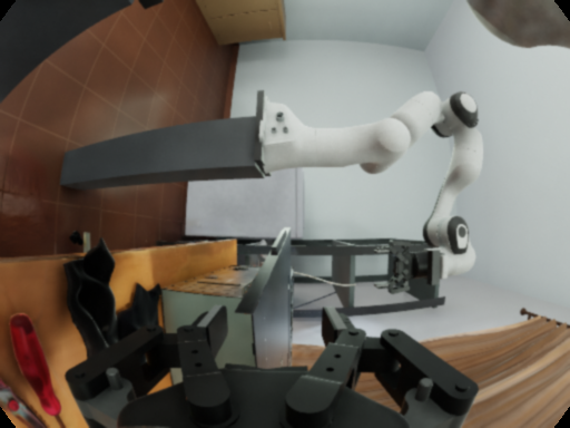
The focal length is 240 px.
Estimate the distance between the camera and the black rag seen at [95, 315]. Roughly 16.2 cm
Need the farther of point [335, 138] and point [420, 349] from the camera. Point [335, 138]
Between the black rag seen at [95, 315] and point [420, 349], what's the distance? Roughly 25.8 cm
